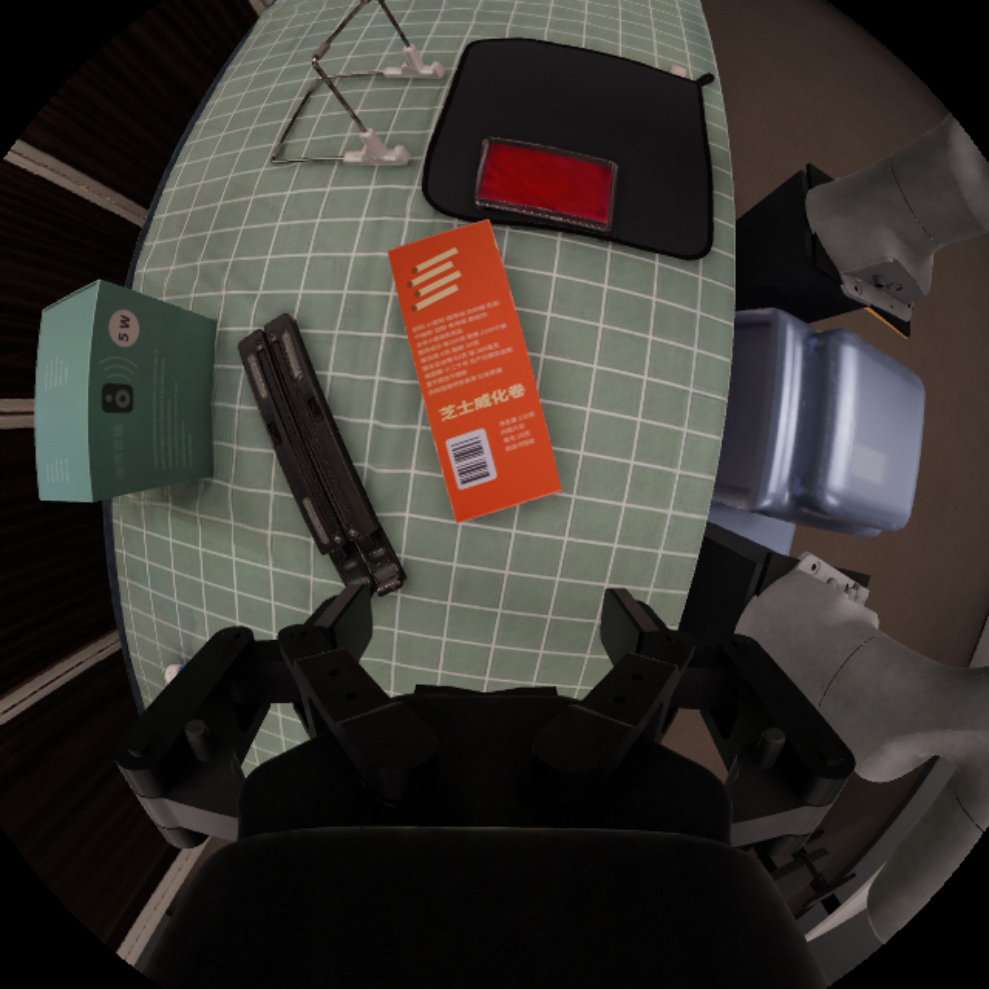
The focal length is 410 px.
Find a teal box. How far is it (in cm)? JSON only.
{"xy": [142, 377], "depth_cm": 23.4}
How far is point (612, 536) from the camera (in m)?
0.359
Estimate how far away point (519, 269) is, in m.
0.322
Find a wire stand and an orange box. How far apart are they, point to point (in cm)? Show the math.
Wire stand: pixel (397, 158), depth: about 28.9 cm
Orange box: pixel (473, 362), depth: about 28.7 cm
Offset across the image: about 23.4 cm
Depth offset = 28.9 - 28.7 = 0.2 cm
Total distance = sqrt(offset across the image^2 + depth offset^2) = sqrt(23.4^2 + 0.2^2) = 23.4 cm
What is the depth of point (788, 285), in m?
0.397
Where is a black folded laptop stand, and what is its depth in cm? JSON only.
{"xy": [312, 444], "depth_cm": 32.8}
